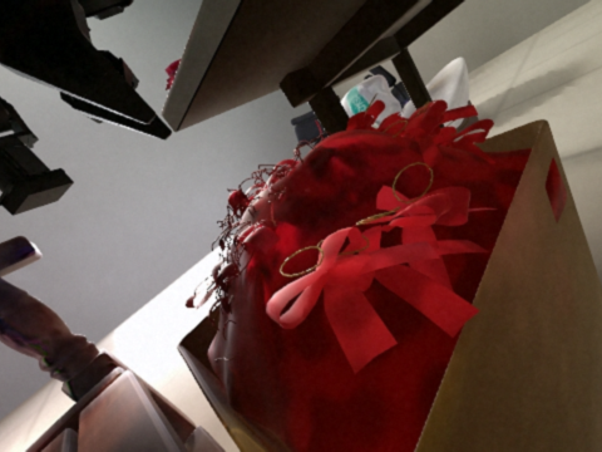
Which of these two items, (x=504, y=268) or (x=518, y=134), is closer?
(x=504, y=268)

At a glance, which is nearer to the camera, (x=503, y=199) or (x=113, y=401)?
(x=503, y=199)

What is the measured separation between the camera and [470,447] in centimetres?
8.8

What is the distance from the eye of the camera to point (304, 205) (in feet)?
0.555

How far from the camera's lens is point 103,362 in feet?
1.339

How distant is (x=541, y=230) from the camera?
159mm

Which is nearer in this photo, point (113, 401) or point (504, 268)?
point (504, 268)

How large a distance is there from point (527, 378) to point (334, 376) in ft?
0.312

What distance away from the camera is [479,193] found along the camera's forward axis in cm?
16.5

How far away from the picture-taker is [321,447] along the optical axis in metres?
0.114

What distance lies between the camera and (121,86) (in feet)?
0.645

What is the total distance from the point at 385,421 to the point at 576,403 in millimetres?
159

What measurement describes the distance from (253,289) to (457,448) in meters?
0.117

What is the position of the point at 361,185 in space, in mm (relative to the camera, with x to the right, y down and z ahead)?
(39, -26, 164)

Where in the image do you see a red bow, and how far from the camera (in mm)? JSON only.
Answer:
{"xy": [374, 338], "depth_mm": 93}

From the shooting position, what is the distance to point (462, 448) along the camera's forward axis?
0.085m

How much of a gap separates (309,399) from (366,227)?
9.0 cm

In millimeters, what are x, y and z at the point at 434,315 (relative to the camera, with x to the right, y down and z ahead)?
(53, 35, 100)
